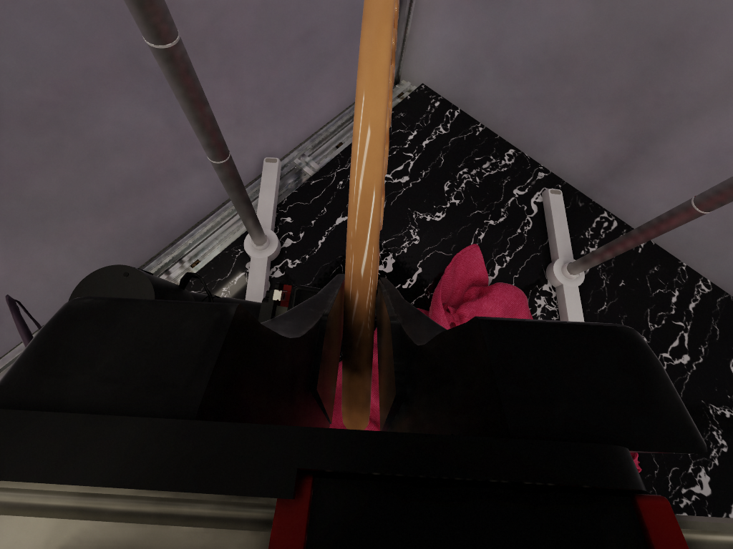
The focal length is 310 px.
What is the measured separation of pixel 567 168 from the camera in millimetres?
650

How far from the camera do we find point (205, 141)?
0.964 ft

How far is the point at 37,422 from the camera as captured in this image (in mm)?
26

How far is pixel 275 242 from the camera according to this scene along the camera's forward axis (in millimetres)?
541

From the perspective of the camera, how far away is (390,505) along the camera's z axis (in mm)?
24

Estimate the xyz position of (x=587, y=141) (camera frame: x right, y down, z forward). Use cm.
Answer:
(42.2, -25.5, 58.7)

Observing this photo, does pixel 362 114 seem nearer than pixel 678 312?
Yes

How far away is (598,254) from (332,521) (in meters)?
0.59

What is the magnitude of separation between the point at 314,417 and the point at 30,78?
1.439 ft

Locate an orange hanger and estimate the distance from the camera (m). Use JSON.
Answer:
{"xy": [366, 229], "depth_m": 0.119}

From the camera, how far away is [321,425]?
0.10 meters

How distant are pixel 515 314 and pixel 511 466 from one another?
1.823 feet

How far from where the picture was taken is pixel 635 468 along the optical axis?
26 mm

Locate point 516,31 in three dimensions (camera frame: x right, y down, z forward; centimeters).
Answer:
(26.4, -42.7, 54.0)

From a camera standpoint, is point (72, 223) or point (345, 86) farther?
point (345, 86)

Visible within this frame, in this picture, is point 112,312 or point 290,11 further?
point 290,11

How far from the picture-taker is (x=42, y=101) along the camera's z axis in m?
0.31

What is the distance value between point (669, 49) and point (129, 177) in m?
0.78
